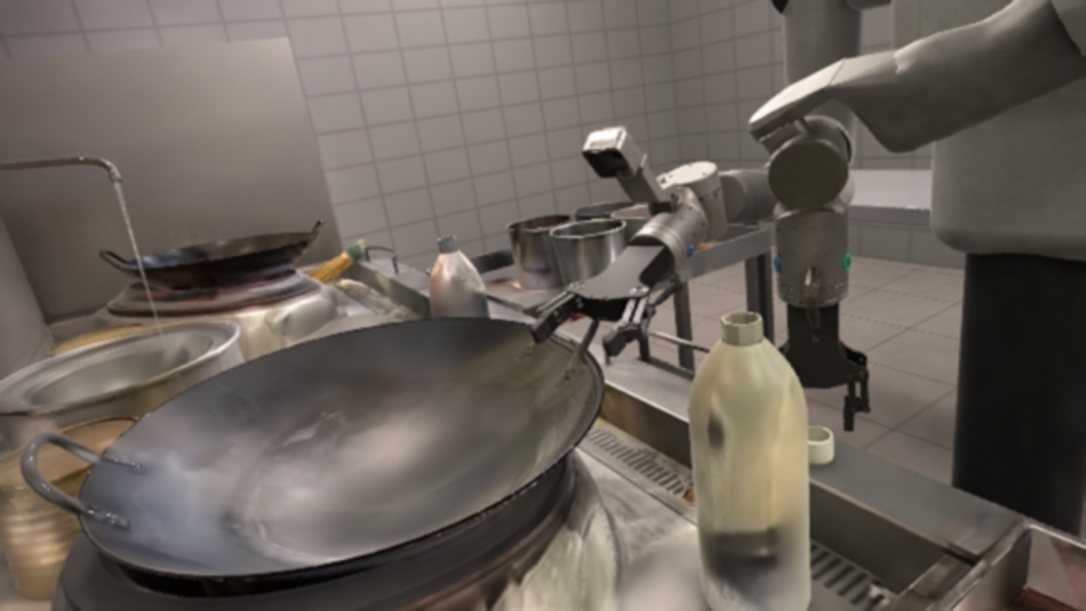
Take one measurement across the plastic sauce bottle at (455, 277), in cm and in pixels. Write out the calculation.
True size: about 7.3 cm
Edge pixels: (431, 277), (480, 277)
Size in pixels = 480 - 431 = 49 px
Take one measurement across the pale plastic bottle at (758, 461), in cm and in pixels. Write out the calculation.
True size: about 8.8 cm
Edge pixels: (692, 463), (807, 460)
Size in pixels = sqrt((807 - 692)^2 + (463 - 460)^2) = 115 px
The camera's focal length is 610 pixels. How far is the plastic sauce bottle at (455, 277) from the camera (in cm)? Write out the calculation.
Distance from the camera = focal length * true size / size in pixels = 610 * 7.3 / 49 = 90.9 cm
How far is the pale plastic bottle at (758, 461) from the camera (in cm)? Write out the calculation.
Distance from the camera = focal length * true size / size in pixels = 610 * 8.8 / 115 = 46.7 cm
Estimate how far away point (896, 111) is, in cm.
41.2
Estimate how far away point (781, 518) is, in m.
0.477
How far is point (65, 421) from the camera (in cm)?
82.0
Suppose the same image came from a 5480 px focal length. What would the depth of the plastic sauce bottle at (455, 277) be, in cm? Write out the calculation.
Distance from the camera = focal length * true size / size in pixels = 5480 * 7.3 / 49 = 816.4 cm
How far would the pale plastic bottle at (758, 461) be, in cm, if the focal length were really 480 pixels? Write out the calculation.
Distance from the camera = focal length * true size / size in pixels = 480 * 8.8 / 115 = 36.7 cm
